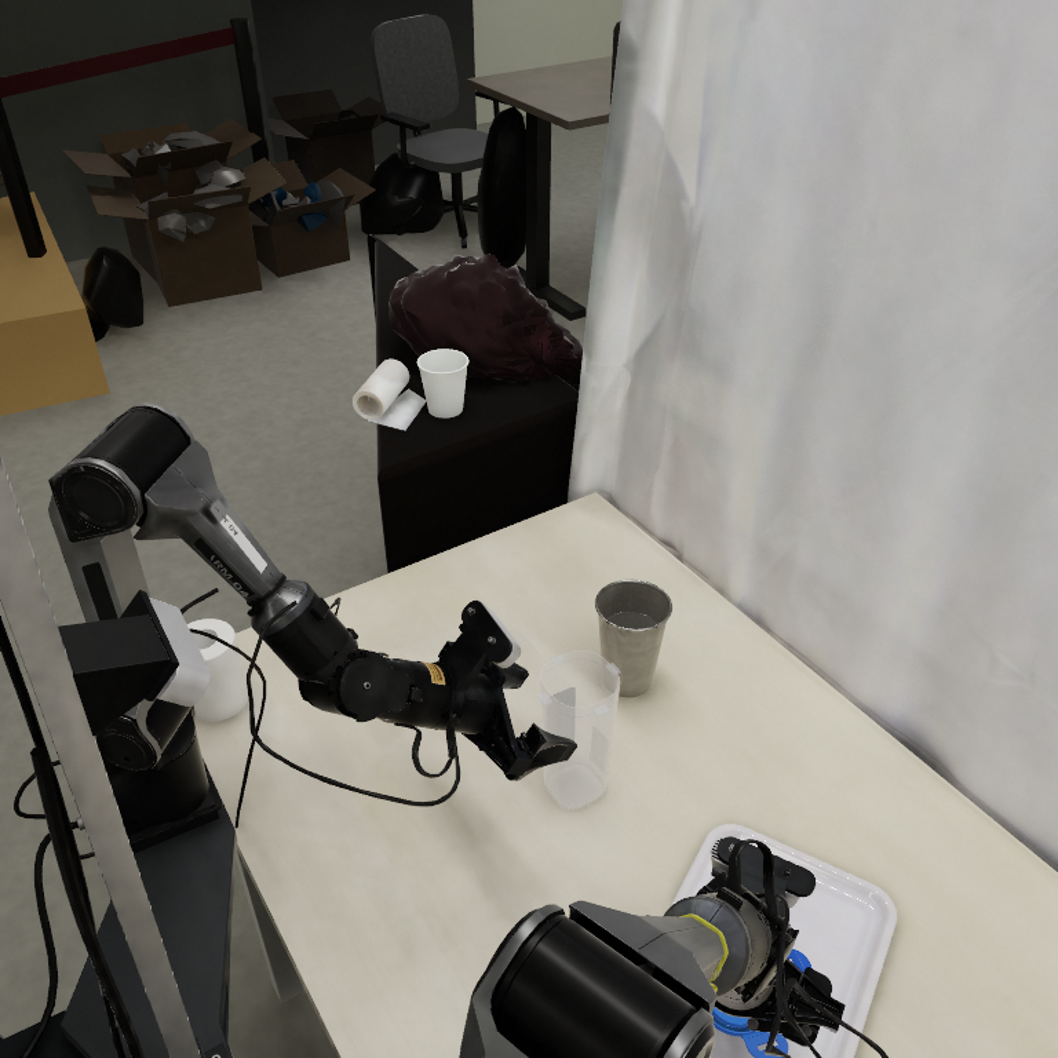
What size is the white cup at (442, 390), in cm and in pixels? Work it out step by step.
Real size ≈ 10.3 cm
Endpoints: (442, 348), (442, 417)
Size in the image = 417 − 348 = 69 px
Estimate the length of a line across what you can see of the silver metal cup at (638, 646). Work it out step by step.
Real size ≈ 14.1 cm
Endpoints: (630, 578), (644, 694)
Size in the image = √((644 − 630)² + (694 − 578)²) = 117 px
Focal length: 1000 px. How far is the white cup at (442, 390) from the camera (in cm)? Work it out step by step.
Distance = focal length × real size ÷ size in the image = 1000 × 10.3 ÷ 69 = 149.3 cm
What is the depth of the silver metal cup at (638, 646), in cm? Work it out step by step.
Distance = focal length × real size ÷ size in the image = 1000 × 14.1 ÷ 117 = 120.5 cm
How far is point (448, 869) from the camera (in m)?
1.016
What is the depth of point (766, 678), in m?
1.229
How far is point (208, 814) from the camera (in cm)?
100.5
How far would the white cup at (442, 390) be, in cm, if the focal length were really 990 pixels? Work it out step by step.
Distance = focal length × real size ÷ size in the image = 990 × 10.3 ÷ 69 = 147.8 cm
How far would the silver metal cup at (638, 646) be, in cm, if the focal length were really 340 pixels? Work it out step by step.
Distance = focal length × real size ÷ size in the image = 340 × 14.1 ÷ 117 = 41.0 cm
